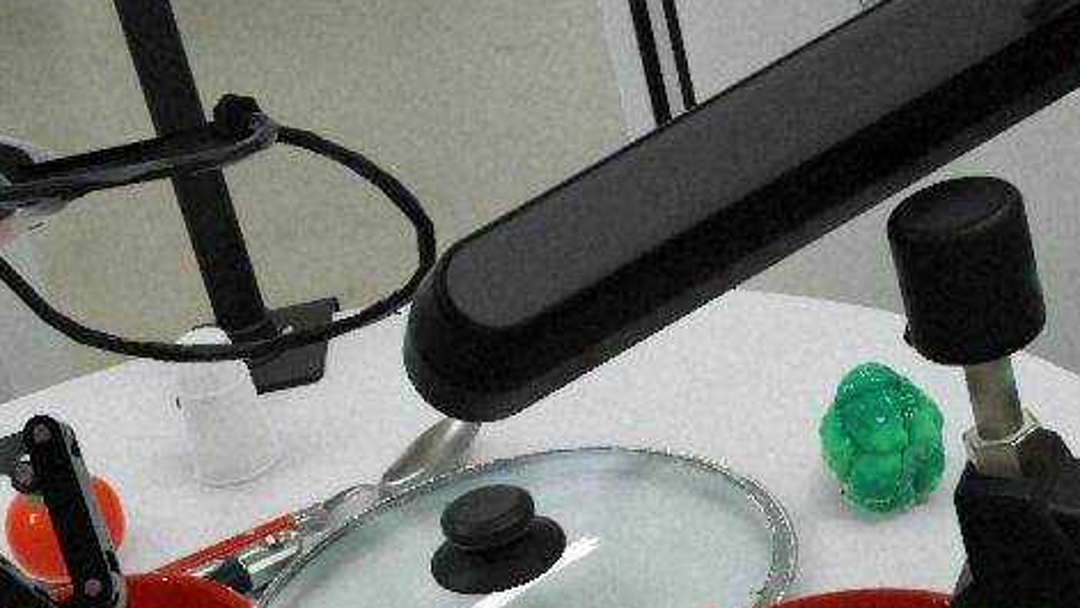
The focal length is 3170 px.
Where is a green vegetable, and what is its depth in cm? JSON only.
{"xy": [879, 418], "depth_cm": 133.7}
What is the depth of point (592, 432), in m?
1.50
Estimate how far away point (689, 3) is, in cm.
264.2
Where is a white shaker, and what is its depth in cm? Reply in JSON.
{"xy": [214, 391], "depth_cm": 153.2}
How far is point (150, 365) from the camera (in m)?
1.69
